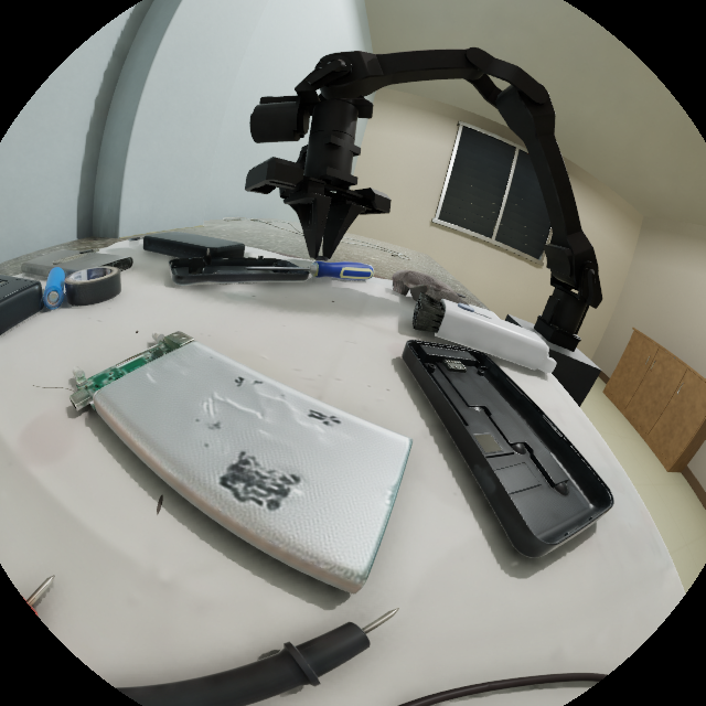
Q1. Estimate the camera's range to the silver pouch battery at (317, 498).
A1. 6.8 centimetres

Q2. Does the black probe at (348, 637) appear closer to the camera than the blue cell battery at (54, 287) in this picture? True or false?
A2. true

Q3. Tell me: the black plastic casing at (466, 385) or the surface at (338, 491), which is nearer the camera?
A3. the surface at (338, 491)

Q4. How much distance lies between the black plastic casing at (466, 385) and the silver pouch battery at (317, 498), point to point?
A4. 12.2 centimetres

